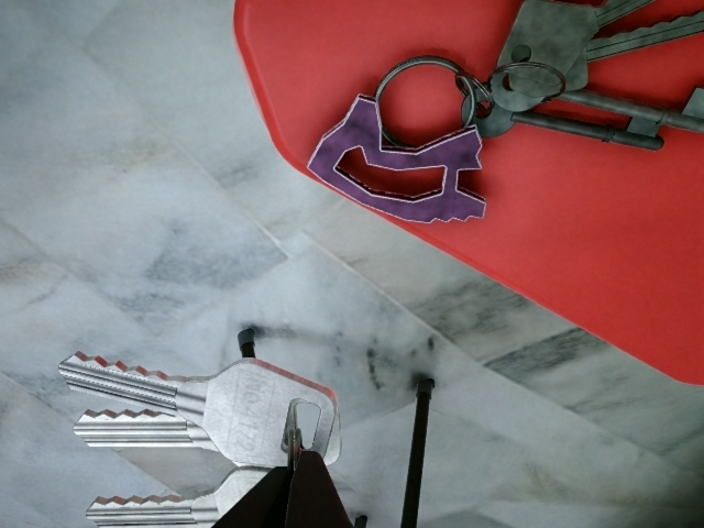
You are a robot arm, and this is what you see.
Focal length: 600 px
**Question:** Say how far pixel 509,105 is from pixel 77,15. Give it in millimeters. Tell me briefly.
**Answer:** roughly 595 millimetres

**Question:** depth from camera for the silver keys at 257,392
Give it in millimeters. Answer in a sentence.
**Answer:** It's roughly 108 millimetres from the lens.

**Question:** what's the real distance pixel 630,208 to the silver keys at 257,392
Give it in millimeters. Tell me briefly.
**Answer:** Best guess: 162 millimetres.

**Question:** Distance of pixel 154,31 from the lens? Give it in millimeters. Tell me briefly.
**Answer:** Somewhere near 636 millimetres.

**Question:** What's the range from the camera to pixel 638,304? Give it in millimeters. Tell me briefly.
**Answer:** 240 millimetres, roughly.

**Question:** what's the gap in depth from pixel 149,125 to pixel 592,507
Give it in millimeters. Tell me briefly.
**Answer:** Close to 416 millimetres.

